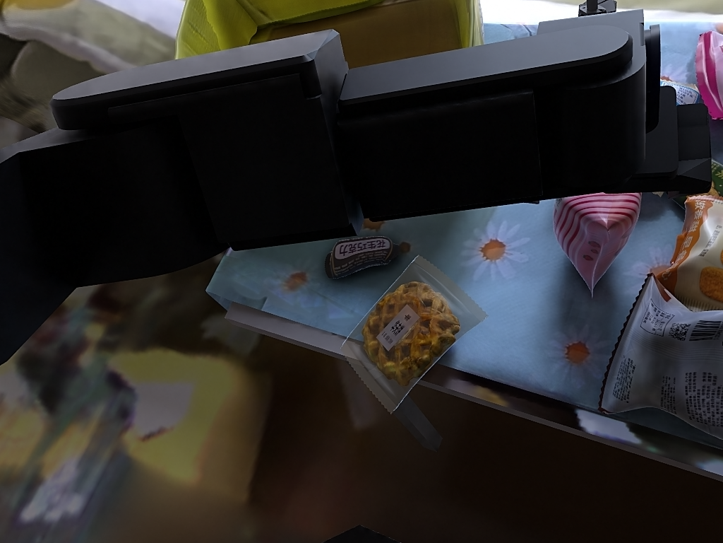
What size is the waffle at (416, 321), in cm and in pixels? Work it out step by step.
Physical size ≈ 12.5 cm
Opposite edges: (360, 378), (455, 283)
Size in the image = √((455 - 360)² + (378 - 283)²) = 134 px
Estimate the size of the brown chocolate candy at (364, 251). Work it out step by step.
Physical size ≈ 7.6 cm
Opposite edges: (324, 263), (394, 243)
Size in the image = √((394 - 324)² + (263 - 243)²) = 73 px
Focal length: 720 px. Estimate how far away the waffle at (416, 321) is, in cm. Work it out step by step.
Distance from the camera = focal length · physical size / size in the image = 720 · 12.5 / 134 = 67.2 cm
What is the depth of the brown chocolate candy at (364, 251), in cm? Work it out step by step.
Distance from the camera = focal length · physical size / size in the image = 720 · 7.6 / 73 = 75.0 cm
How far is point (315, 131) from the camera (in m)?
0.369
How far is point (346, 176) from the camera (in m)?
0.397
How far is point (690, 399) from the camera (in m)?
0.529
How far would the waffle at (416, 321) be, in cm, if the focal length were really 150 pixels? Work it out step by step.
Distance from the camera = focal length · physical size / size in the image = 150 · 12.5 / 134 = 14.0 cm
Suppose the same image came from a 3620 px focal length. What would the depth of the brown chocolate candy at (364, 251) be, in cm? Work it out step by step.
Distance from the camera = focal length · physical size / size in the image = 3620 · 7.6 / 73 = 376.9 cm
